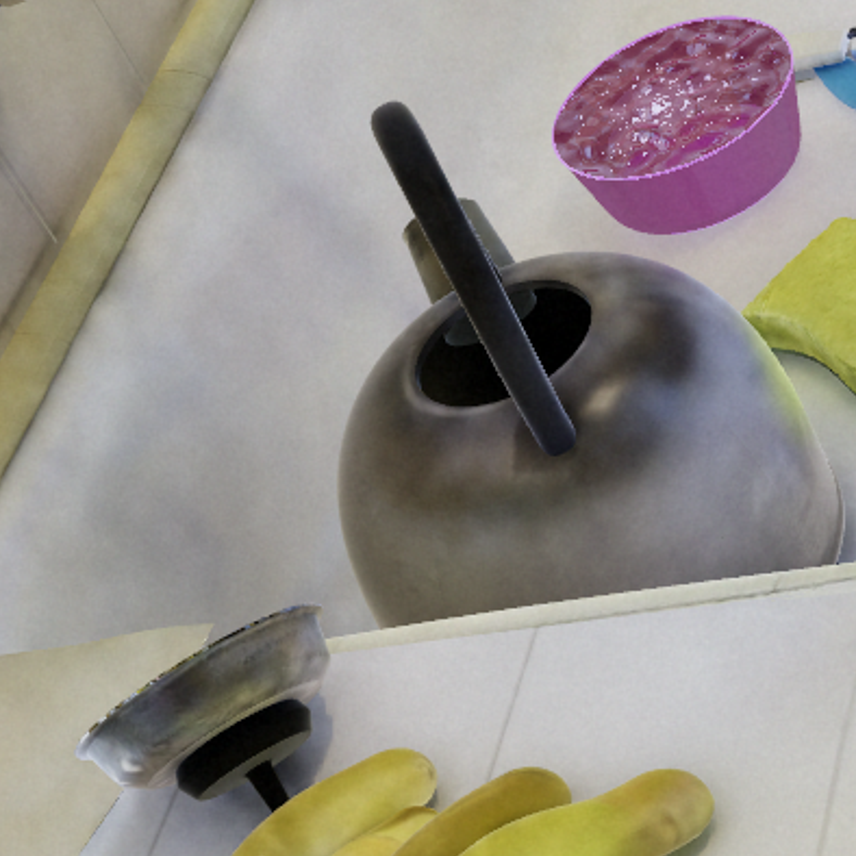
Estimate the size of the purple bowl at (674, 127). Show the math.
Physical size ≈ 11.2 cm
Edge pixels: (571, 173), (794, 84)
Size in the image = √((794 − 571)² + (173 − 84)²) = 240 px
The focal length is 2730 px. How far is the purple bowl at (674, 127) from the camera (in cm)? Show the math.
Depth = focal length × physical size / size in the image = 2730 × 11.2 / 240 = 127.4 cm
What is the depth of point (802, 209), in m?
1.27
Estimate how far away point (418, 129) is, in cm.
96.2
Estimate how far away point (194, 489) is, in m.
1.11
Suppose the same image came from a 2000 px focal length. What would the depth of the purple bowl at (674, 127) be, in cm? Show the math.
Depth = focal length × physical size / size in the image = 2000 × 11.2 / 240 = 93.3 cm
